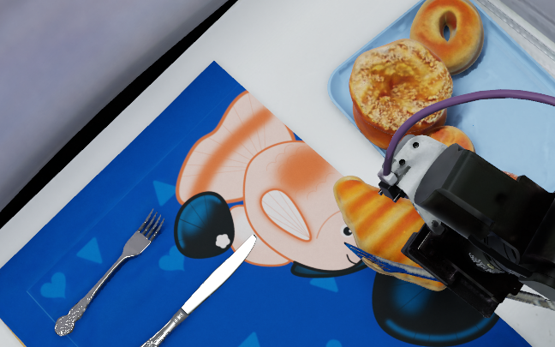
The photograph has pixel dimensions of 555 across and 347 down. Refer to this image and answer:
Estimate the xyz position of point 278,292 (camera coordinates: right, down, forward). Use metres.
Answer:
(0.002, 0.144, 1.287)

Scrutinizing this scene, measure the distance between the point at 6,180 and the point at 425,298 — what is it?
542mm

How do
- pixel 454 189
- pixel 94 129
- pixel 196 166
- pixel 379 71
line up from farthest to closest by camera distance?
pixel 94 129, pixel 196 166, pixel 379 71, pixel 454 189

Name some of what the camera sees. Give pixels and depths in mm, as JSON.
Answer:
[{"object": "bread", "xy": [430, 25], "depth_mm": 1337}, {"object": "silver fork", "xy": [133, 248], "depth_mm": 1333}]

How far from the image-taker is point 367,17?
1.393 metres

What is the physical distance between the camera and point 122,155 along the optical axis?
1382 millimetres

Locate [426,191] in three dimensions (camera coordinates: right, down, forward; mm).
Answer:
(115, 14, 818)

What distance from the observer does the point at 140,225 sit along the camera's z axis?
134.6 centimetres

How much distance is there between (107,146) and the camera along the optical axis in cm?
139.4

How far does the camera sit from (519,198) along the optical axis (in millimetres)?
793

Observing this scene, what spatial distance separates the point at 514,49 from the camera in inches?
52.49

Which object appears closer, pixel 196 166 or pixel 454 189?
pixel 454 189

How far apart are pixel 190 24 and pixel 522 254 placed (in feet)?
2.434

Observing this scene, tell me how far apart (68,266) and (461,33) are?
570 millimetres

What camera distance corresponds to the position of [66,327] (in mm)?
1314

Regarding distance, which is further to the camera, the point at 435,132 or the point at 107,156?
the point at 107,156

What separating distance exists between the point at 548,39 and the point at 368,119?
276mm

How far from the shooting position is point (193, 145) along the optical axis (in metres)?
1.370
